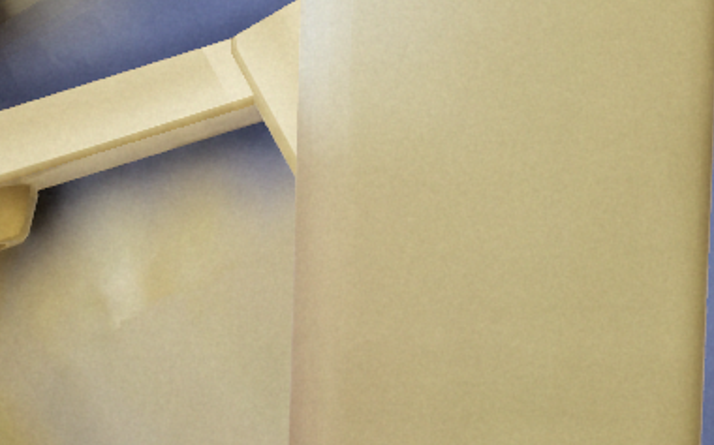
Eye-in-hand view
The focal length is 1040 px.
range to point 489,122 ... 7.5 centimetres.
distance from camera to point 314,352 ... 7.9 centimetres.
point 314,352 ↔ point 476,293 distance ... 1.3 centimetres.
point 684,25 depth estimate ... 7.3 centimetres.
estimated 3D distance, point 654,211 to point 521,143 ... 1.1 centimetres.
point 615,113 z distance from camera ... 7.4 centimetres.
